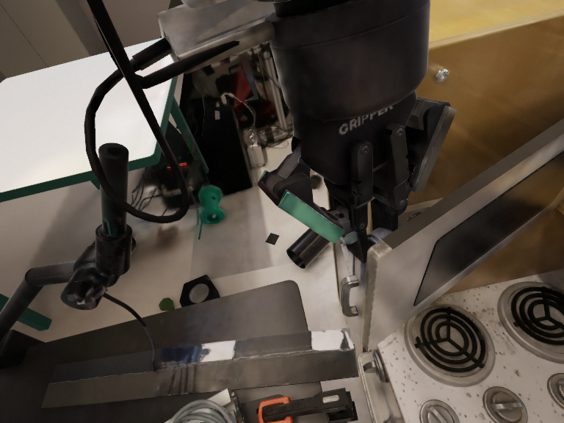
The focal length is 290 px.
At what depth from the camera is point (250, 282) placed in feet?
4.201

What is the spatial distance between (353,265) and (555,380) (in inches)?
12.95

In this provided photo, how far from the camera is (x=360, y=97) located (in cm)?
12.8

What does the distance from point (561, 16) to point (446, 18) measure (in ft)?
0.339

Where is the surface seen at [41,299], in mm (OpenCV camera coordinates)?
(-1172, 431, 1427)

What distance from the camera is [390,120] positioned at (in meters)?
0.171

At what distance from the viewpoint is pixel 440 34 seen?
10.74 inches

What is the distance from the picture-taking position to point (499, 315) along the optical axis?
0.501m

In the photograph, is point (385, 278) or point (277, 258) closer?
point (385, 278)

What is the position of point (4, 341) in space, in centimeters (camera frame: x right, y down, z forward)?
(-42.5, 19.9, 44.9)

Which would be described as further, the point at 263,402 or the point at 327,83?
the point at 263,402

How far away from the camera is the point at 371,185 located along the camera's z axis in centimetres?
17.4

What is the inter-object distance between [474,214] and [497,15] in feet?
0.690

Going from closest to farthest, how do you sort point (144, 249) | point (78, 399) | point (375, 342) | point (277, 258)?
point (375, 342) < point (78, 399) < point (277, 258) < point (144, 249)

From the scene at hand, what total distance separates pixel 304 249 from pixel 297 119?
1.086 meters

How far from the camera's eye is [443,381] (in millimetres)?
452

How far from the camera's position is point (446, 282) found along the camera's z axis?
0.286m
